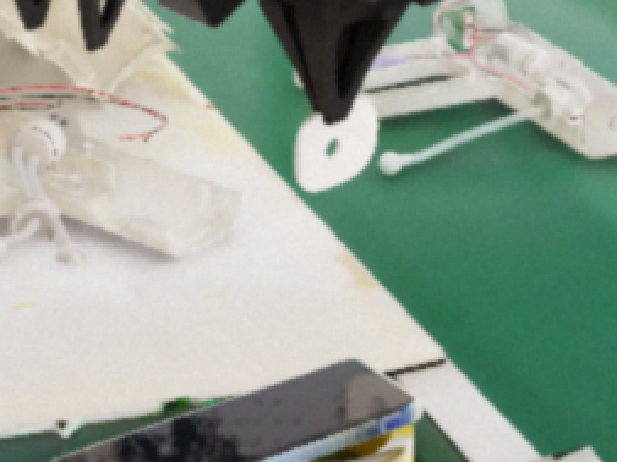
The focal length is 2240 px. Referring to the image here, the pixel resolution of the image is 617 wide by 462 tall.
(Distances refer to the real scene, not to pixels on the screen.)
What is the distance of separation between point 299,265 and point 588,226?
0.226m

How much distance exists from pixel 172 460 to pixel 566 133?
1.811ft

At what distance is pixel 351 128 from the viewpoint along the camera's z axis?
1180 millimetres

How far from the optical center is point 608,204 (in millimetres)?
1432

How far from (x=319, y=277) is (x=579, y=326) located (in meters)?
0.153

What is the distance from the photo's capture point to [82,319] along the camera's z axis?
1197 mm

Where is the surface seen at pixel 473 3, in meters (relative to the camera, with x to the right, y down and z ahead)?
(0.121, -0.168, 1.645)

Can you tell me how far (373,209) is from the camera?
1411 millimetres

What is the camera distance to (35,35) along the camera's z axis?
1.450 meters

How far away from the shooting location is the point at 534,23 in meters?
1.743

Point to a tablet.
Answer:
(277,414)

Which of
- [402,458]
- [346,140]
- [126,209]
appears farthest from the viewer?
[126,209]

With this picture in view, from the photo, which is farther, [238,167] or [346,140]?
[238,167]

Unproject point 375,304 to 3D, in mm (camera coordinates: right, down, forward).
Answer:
(37, 40, 1225)

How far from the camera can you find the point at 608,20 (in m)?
1.756

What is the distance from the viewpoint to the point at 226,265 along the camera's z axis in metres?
1.263

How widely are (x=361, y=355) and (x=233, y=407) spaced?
117 millimetres
